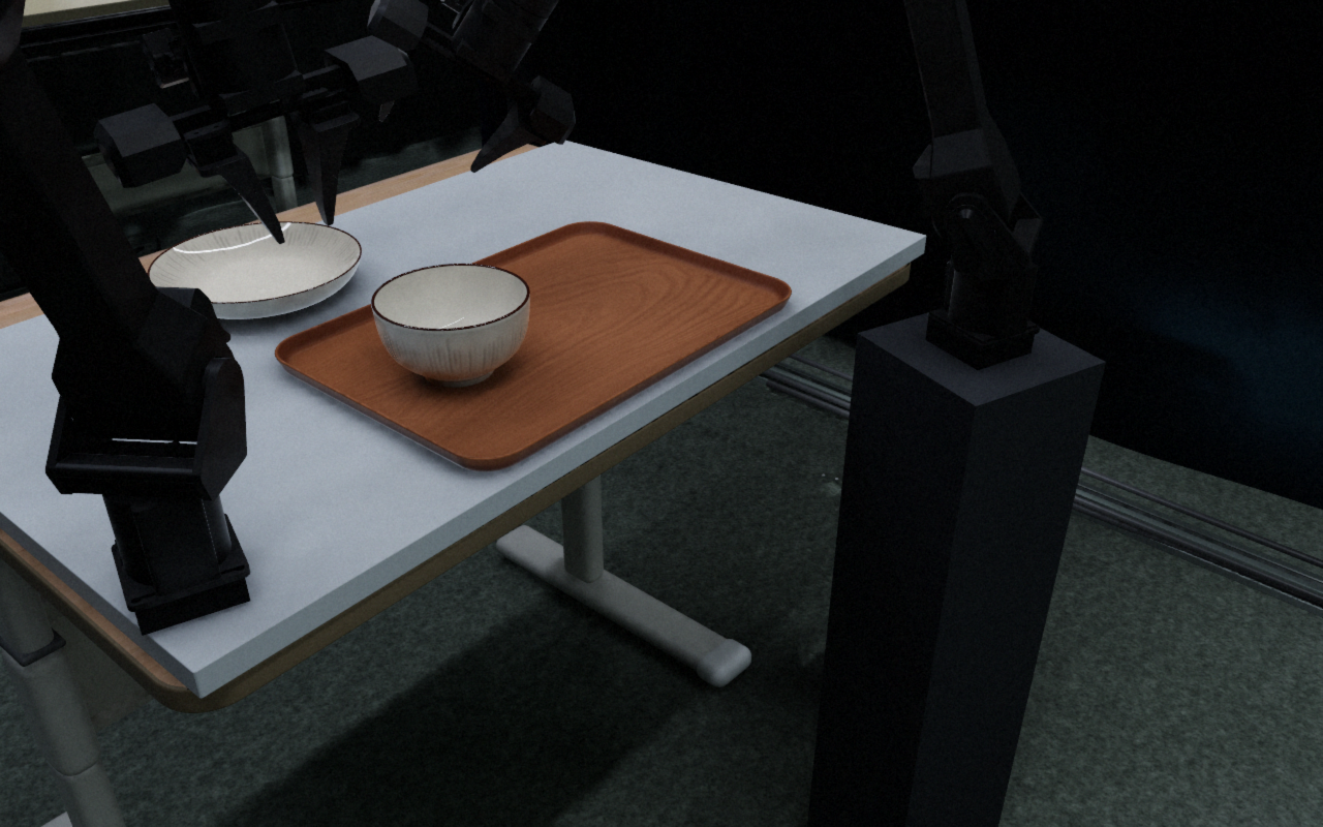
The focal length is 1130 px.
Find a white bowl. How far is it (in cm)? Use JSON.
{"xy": [445, 327], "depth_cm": 90.1}
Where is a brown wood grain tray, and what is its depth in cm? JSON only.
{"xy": [660, 301], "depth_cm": 98.6}
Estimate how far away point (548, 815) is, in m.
1.307
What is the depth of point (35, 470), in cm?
76.5
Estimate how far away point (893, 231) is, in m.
1.140
